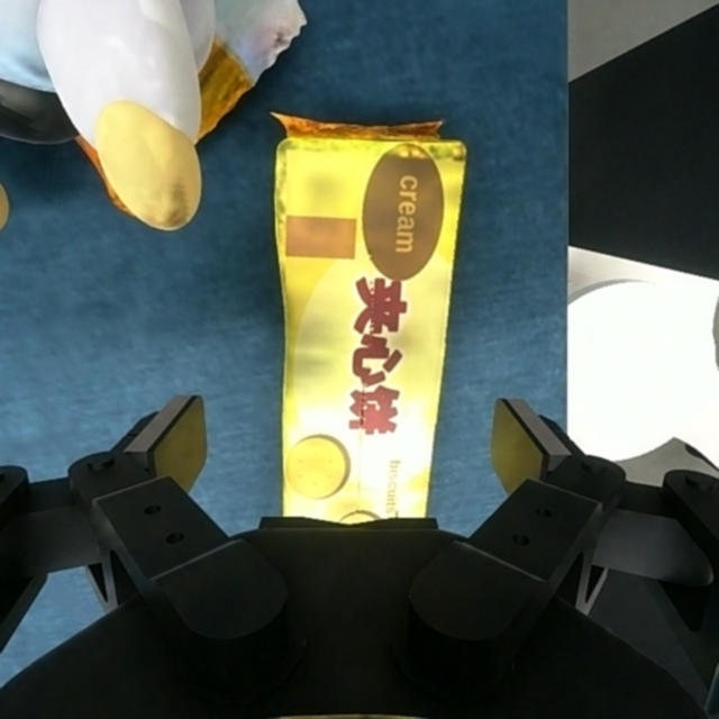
**What's the distance from my viewpoint to the yellow snack package at x=353, y=378 in centimetres?**
The camera is 16.4 cm from the yellow snack package at x=353, y=378.

**How much distance lies between the yellow snack package at x=353, y=378 and point x=371, y=617, point to point in centimetres?**
The distance is about 10.1 cm.

**Tell me how far into the scene point x=315, y=658 sits, measured from the camera. (Unit: centimetres)**
Estimated at 6.0 cm.

**Can you tell if point x=103, y=467 is closer to the camera than point x=48, y=132? (Y/N)**
Y

**Give me the range from the camera to point x=371, y=617. (Unit: centimetres)**
6.6 cm or so.

